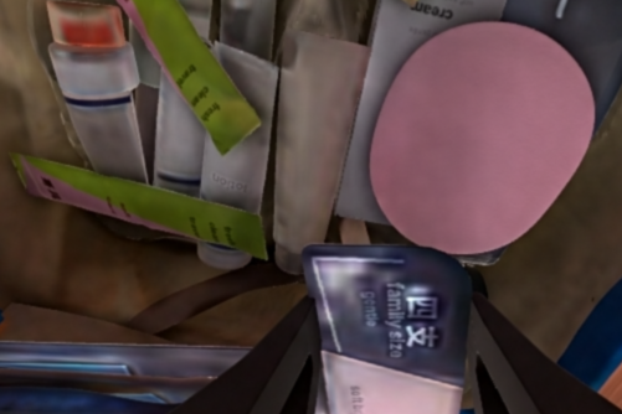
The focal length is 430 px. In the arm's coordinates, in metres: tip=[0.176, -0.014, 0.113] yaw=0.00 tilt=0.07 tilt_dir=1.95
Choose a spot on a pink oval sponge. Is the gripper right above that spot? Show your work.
Pink oval sponge: pixel (497, 165)
Where the gripper would land: (396, 177)
Error right in the picture ~ 0.042 m
Error up in the picture ~ 0.008 m
Picture right, in the arm's axes = (cos(yaw), sin(yaw)) = (cos(0.00), sin(0.00)) = (1.000, 0.000)
Picture up, in the arm's axes = (-sin(yaw), cos(yaw)) = (0.000, 1.000)
Move = error right * picture right + error up * picture up = 0.042 * (1.000, 0.000) + 0.008 * (0.000, 1.000) = (0.042, 0.008) m
New position = tip + move = (0.176, -0.014) + (0.042, 0.008) = (0.218, -0.006) m
Length of the move = sqrt(0.042**2 + 0.008**2) = 0.043 m
Lined up (within 0.02 m)? 0.043 >= 0.02, so no
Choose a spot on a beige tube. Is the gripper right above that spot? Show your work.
Beige tube: pixel (312, 87)
Where the gripper would land: (396, 177)
Error right in the picture ~ -0.034 m
Error up in the picture ~ 0.039 m
Picture right, in the arm's axes = (cos(yaw), sin(yaw)) = (cos(0.00), sin(0.00)) = (1.000, 0.000)
Picture up, in the arm's axes = (-sin(yaw), cos(yaw)) = (0.000, 1.000)
Move = error right * picture right + error up * picture up = -0.034 * (1.000, 0.000) + 0.039 * (0.000, 1.000) = (-0.034, 0.039) m
New position = tip + move = (0.176, -0.014) + (-0.034, 0.039) = (0.142, 0.025) m
Length of the move = sqrt((-0.034)**2 + 0.039**2) = 0.052 m
Lined up (within 0.02 m)? 0.052 >= 0.02, so no
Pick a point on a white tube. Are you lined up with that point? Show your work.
White tube: pixel (112, 149)
Where the gripper would land: (396, 177)
Error right in the picture ~ -0.123 m
Error up in the picture ~ 0.017 m
Picture right, in the arm's axes = (cos(yaw), sin(yaw)) = (cos(0.00), sin(0.00)) = (1.000, 0.000)
Picture up, in the arm's axes = (-sin(yaw), cos(yaw)) = (0.000, 1.000)
Move = error right * picture right + error up * picture up = -0.123 * (1.000, 0.000) + 0.017 * (0.000, 1.000) = (-0.123, 0.017) m
New position = tip + move = (0.176, -0.014) + (-0.123, 0.017) = (0.053, 0.003) m
Length of the move = sqrt((-0.123)**2 + 0.017**2) = 0.124 m
Lined up (within 0.02 m)? 0.124 >= 0.02, so no
